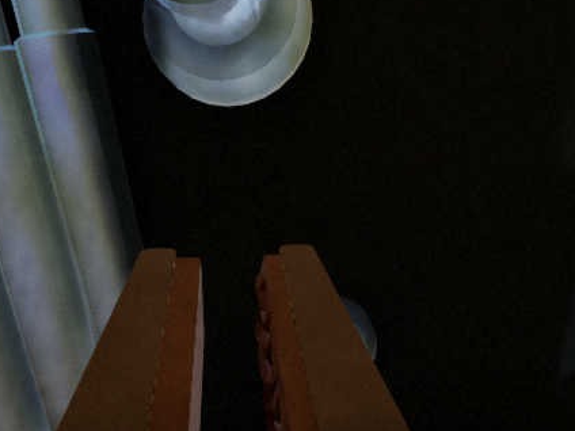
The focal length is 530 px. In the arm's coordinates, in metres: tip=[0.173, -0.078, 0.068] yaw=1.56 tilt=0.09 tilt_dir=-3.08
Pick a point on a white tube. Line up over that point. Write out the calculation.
White tube: at (77, 87)
Spot straight below the gripper: (227, 162)
Error right in the image ≈ -0.032 m
Error up in the image ≈ 0.021 m
Image right, in the arm's axes = (cos(yaw), sin(yaw)) = (cos(1.56), sin(1.56)) = (0.011, 1.000)
Image up, in the arm's axes = (-sin(yaw), cos(yaw)) = (-1.000, 0.011)
Move = error right · image right + error up · image up = -0.032 · (0.011, 1.000) + 0.021 · (-1.000, 0.011) = (-0.021, -0.032) m
Goal = tip + move = (0.173, -0.078) + (-0.021, -0.032) = (0.152, -0.110) m
Distance to move = √((-0.021)² + (-0.032)²) = 0.038 m
Lined up before the move (within 0.02 m)? 0.038 ≥ 0.02, so no
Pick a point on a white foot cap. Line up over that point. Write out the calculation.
White foot cap: at (214, 19)
Spot straight below the gripper: (227, 162)
Error right in the image ≈ -0.002 m
Error up in the image ≈ 0.034 m
Image right, in the arm's axes = (cos(yaw), sin(yaw)) = (cos(1.56), sin(1.56)) = (0.011, 1.000)
Image up, in the arm's axes = (-sin(yaw), cos(yaw)) = (-1.000, 0.011)
Move = error right · image right + error up · image up = -0.002 · (0.011, 1.000) + 0.034 · (-1.000, 0.011) = (-0.034, -0.002) m
Goal = tip + move = (0.173, -0.078) + (-0.034, -0.002) = (0.139, -0.080) m
Distance to move = √((-0.034)² + (-0.002)²) = 0.034 m
Lined up before the move (within 0.02 m)? 0.034 ≥ 0.02, so no
